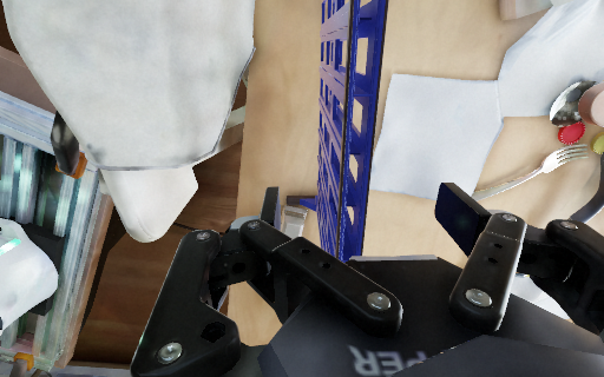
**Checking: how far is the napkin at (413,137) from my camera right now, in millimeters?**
Measured from the camera, the napkin at (413,137) is 407 millimeters away.

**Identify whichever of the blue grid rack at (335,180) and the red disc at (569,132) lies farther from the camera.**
From the camera's viewpoint, the farther of the blue grid rack at (335,180) and the red disc at (569,132) is the red disc.

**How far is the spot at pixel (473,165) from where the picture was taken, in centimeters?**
In this image, the depth of the spot at pixel (473,165) is roughly 42.5 centimeters.

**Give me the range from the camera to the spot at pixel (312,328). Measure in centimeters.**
The estimated depth of the spot at pixel (312,328) from the camera is 7.6 centimeters.

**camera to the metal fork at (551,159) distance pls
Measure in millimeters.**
The metal fork at (551,159) has a depth from the camera of 425 millimeters.

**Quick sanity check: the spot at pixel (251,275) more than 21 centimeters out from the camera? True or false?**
False

